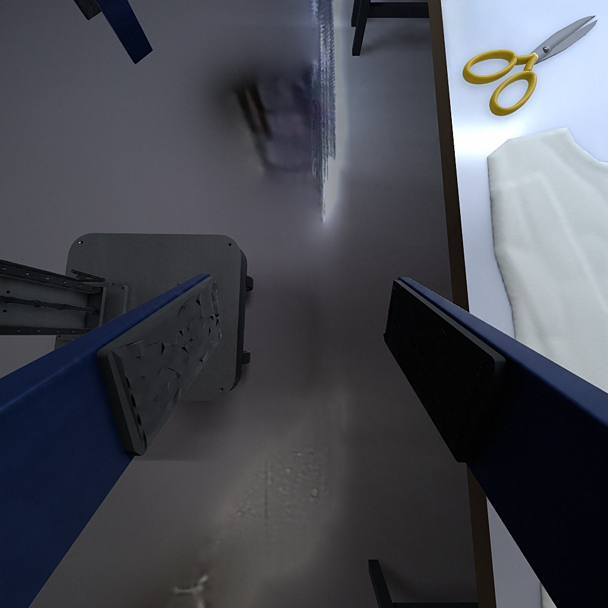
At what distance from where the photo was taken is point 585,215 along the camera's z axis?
1.046 ft

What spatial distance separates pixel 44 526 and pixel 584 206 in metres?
0.527

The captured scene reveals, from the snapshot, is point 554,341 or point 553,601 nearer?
point 553,601

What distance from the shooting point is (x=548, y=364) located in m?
0.037

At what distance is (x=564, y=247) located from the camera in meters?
0.311

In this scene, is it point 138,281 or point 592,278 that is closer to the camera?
point 592,278

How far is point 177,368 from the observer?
62 millimetres

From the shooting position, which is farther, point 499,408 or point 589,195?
point 589,195

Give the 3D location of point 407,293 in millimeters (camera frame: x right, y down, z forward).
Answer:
(32, -3, 75)

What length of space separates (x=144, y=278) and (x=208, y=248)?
0.717 ft

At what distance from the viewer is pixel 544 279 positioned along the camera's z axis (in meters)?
0.305

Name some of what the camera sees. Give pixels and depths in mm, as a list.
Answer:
- yellow handled scissors (564,43): 357 mm

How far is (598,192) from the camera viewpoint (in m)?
0.325

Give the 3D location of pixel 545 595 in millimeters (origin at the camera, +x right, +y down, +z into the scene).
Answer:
(266, 321, 263)

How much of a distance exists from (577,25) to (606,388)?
52.9 centimetres

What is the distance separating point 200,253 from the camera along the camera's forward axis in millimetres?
766

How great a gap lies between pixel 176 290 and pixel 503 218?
0.403 metres

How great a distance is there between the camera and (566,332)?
0.297 metres
